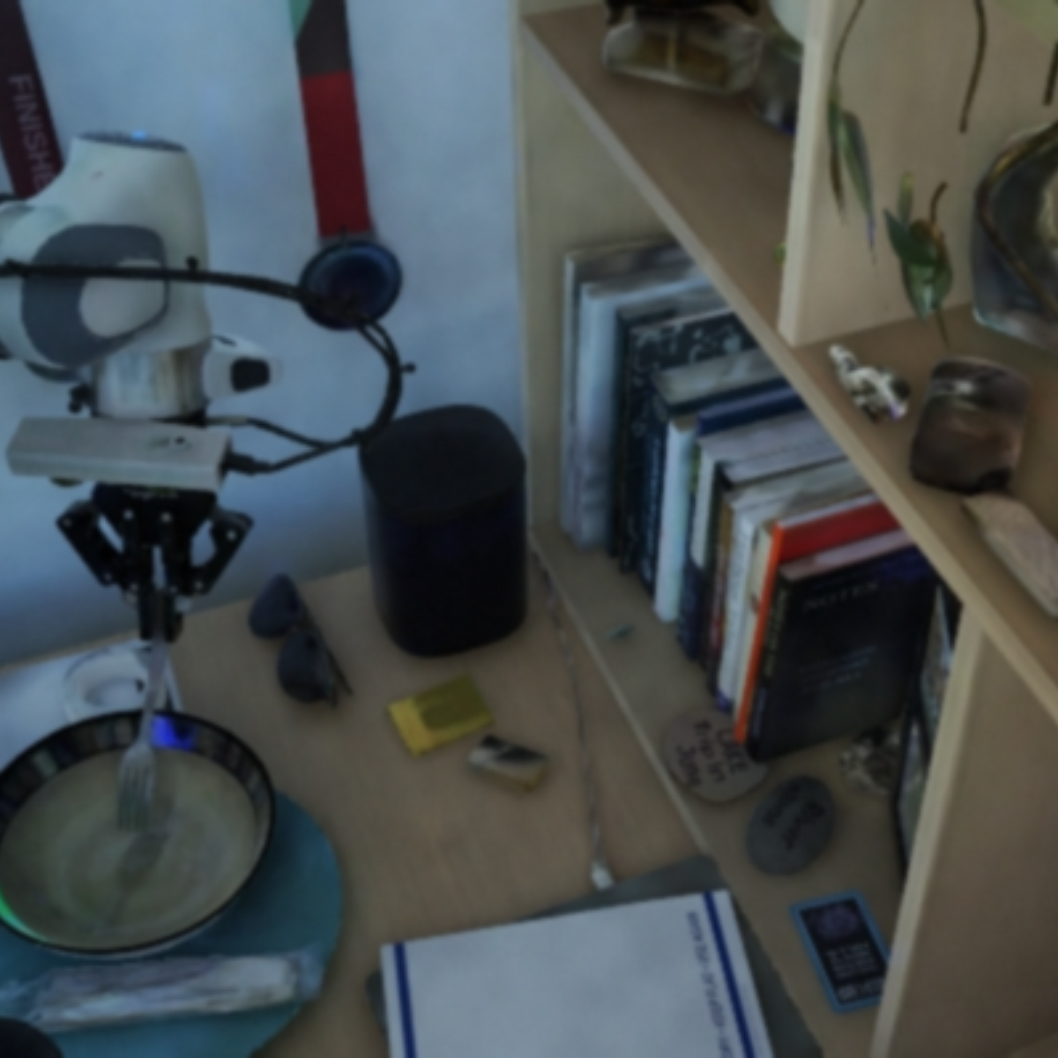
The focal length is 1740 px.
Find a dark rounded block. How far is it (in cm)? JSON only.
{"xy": [958, 424], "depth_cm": 84.9}
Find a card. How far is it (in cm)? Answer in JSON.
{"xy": [823, 924], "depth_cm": 121.2}
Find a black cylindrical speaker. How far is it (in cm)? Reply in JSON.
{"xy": [429, 556], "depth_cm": 131.6}
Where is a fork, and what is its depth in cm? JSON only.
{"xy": [141, 760], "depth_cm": 121.9}
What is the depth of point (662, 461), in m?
1.332
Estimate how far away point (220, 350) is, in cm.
117.3
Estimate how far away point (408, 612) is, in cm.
135.9
